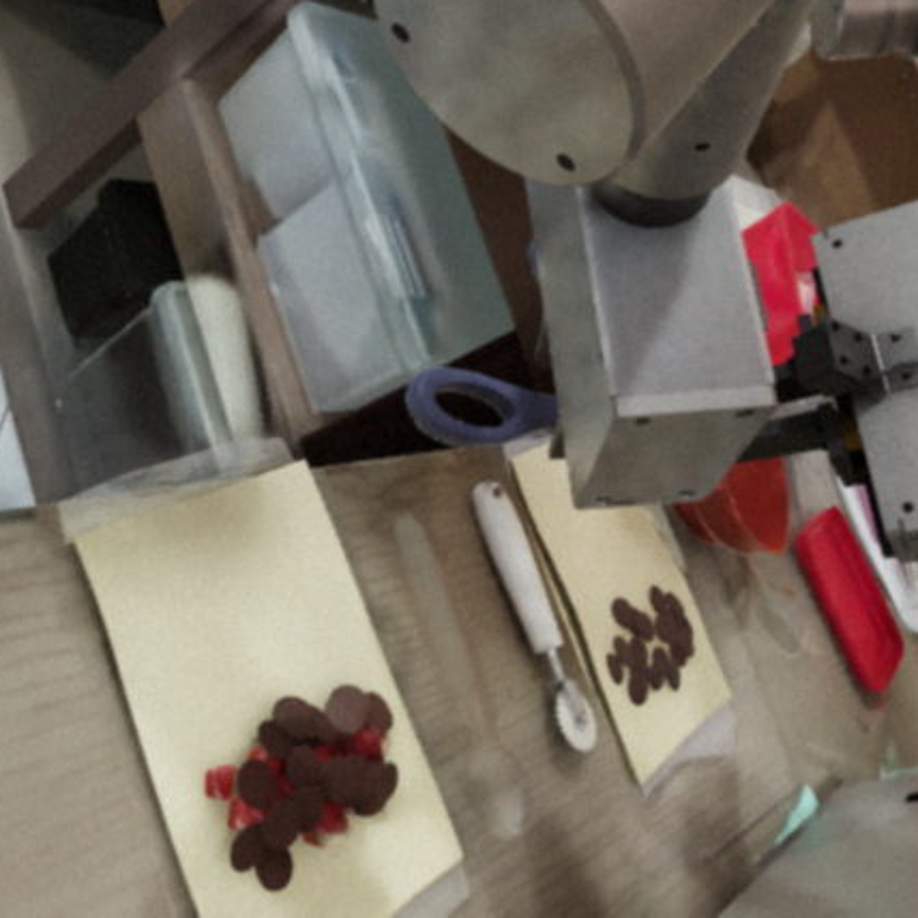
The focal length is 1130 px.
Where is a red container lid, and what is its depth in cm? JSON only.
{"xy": [839, 569], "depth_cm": 111.4}
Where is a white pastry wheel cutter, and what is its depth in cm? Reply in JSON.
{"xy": [543, 633], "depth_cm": 69.9}
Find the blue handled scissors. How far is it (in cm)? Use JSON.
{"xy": [447, 430], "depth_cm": 45.7}
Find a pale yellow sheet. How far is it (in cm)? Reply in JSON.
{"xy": [584, 563], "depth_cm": 79.3}
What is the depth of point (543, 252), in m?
0.392
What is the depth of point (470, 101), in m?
0.191
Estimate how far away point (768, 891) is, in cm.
75.3
